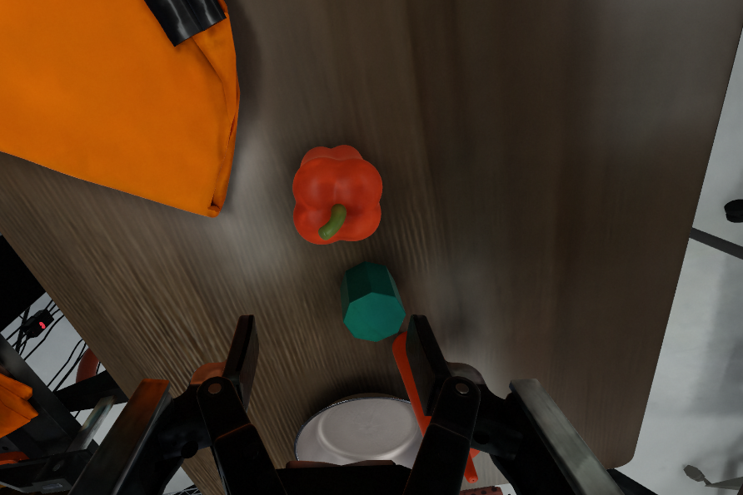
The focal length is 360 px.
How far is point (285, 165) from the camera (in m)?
0.223
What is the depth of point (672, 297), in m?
0.271
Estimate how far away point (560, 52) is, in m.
0.194
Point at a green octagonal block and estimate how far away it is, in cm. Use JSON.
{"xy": [381, 315], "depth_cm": 23.0}
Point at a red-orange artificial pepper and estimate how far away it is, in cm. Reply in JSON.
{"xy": [328, 217], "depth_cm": 17.9}
